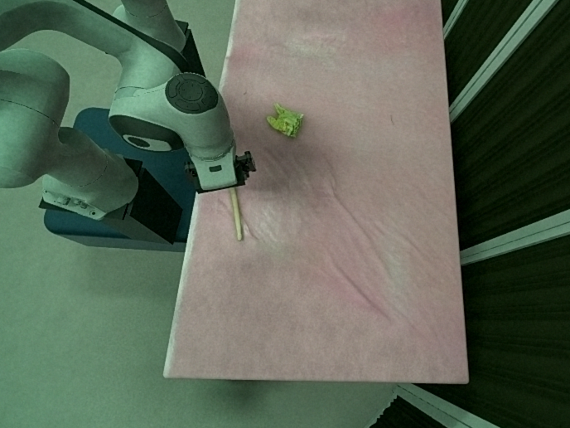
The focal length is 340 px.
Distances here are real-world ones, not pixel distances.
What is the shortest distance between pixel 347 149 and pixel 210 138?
1.856 feet

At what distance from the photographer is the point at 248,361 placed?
87.1 centimetres

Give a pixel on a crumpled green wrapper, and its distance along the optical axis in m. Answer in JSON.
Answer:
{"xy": [290, 120], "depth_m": 1.030}

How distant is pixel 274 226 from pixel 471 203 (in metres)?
0.85

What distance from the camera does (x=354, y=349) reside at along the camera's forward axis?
87.4 centimetres

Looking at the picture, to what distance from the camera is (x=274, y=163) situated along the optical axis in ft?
3.36

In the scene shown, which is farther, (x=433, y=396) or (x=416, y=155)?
(x=433, y=396)

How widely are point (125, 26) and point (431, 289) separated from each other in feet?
2.92

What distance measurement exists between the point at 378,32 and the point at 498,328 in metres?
1.07

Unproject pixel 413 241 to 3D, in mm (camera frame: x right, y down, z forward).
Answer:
(377, 81, 955)

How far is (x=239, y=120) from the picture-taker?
41.92 inches

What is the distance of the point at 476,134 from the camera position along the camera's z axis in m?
1.18

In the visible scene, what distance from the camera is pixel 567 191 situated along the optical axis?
2.734 feet

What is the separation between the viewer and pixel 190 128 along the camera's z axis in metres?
0.54

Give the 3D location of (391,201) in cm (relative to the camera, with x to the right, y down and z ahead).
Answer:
(32.2, -3.6, 99.0)

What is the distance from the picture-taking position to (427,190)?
39.42 inches

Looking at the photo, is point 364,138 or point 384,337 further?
point 364,138

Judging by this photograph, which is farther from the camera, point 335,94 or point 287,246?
point 335,94
